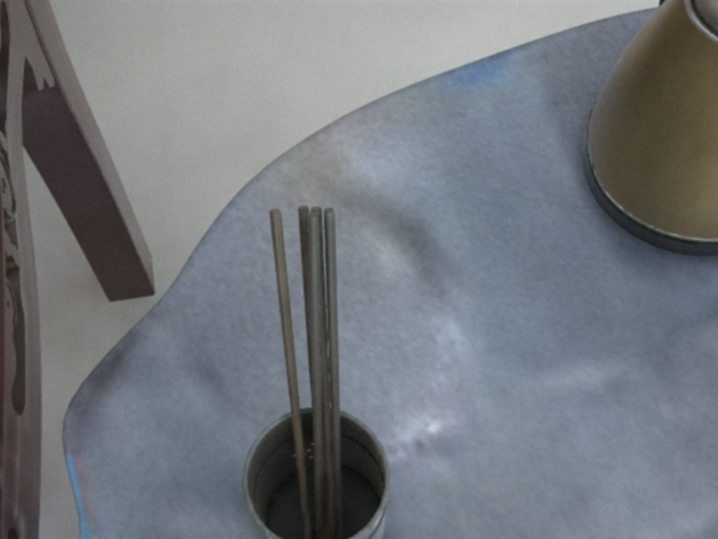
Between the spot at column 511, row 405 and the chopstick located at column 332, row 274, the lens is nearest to the chopstick located at column 332, row 274.
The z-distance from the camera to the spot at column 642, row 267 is 76 cm.
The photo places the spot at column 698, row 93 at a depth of 64 cm.
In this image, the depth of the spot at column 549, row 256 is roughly 77 cm.
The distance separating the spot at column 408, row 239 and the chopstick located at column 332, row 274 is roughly 22 cm.
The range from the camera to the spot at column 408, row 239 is 78 cm.
